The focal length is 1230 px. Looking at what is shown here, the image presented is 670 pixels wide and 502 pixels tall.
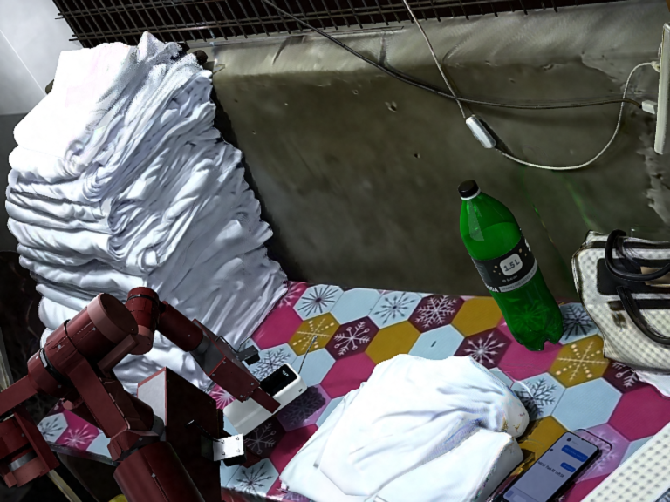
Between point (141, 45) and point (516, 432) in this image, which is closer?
point (516, 432)

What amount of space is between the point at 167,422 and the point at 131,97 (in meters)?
0.991

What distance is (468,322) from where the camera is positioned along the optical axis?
2144 mm

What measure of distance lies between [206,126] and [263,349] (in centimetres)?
44.2

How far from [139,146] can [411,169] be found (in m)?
0.478

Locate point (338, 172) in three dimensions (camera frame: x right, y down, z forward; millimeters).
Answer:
(7, -142, 2211)

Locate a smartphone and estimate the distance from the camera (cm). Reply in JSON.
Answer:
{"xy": [579, 451], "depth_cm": 178.5}

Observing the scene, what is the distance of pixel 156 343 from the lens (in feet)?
7.525

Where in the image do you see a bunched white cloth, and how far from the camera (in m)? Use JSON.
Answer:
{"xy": [411, 401], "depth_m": 1.875}

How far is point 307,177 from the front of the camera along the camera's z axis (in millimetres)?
2273

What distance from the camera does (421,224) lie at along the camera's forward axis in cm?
219.1

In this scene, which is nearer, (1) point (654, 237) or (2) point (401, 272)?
(1) point (654, 237)

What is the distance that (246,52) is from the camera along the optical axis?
223.6 cm

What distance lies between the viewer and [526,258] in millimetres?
1914

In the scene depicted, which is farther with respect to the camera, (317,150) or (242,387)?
(317,150)

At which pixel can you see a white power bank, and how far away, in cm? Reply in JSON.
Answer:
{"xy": [290, 384], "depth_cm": 210.8}

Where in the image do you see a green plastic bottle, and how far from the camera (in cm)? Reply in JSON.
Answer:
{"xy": [501, 249], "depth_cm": 188.6}

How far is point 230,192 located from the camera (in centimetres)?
233.8

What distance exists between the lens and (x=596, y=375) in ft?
6.238

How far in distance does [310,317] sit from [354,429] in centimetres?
47.0

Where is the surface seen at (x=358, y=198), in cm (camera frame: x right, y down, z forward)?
(4.2, -9.6, 223.6)
